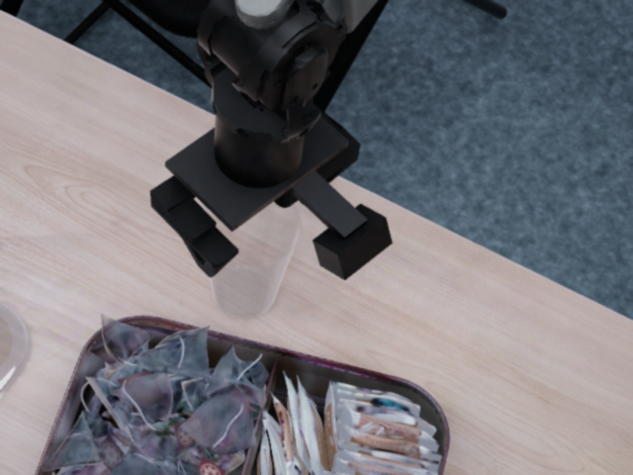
<question>Identify the one closer to the camera: the point at (537, 97) or the point at (429, 247).</question>
<answer>Pretty sure it's the point at (429, 247).</answer>
<question>Camera-wise, the point at (152, 97) or the mesh tea bag at (219, 427), which is closer?</question>
<answer>The nearer one is the mesh tea bag at (219, 427).</answer>
<question>Pick the farther one: the point at (62, 29) or the point at (505, 272).</question>
<answer>The point at (62, 29) lies farther out.</answer>
<question>Estimate how far from the lens the point at (415, 139) is.</question>
<answer>6.8 feet, roughly.</answer>
<question>What's the distance from my viewpoint to the point at (252, 376)?</question>
<answer>Depth: 3.7 feet.</answer>
<question>Could you tell me how far apart the point at (429, 247) and the mesh tea bag at (219, 427) really are?</question>
<answer>Best guess: 0.8 feet.</answer>
